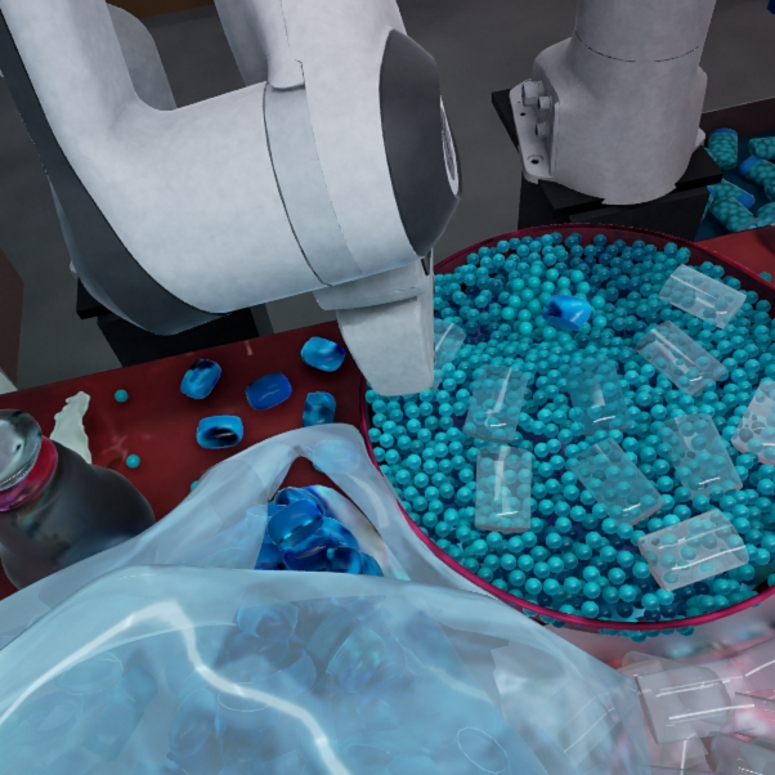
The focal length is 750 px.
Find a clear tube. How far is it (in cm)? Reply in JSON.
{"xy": [689, 700], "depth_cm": 40.4}
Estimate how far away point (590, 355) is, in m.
0.560
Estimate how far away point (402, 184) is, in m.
0.302
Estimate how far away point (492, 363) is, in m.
0.561
